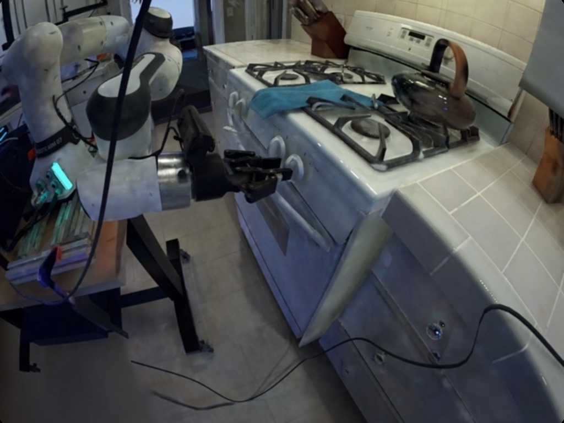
Ranking the surface at (299,366) and the dark green kettle at (439,96) by depth, the farther comes out as the surface at (299,366).
Given the stove knob at (271,152) and the burner grate at (417,151), the farther one from the lens is the stove knob.
The estimated depth of the surface at (142,104) from the camera is 26.4 cm.
In camera coordinates, the surface at (383,120) has a depth of 52.4 cm.
Of the surface at (467,147) and the surface at (509,183), the lower depth value goes to the surface at (509,183).
Between the surface at (231,239) and the surface at (429,285), the object deeper in the scene is the surface at (231,239).
The direct distance between the burner grate at (417,151) and the dark green kettle at (439,96) works out to 15.9 cm.
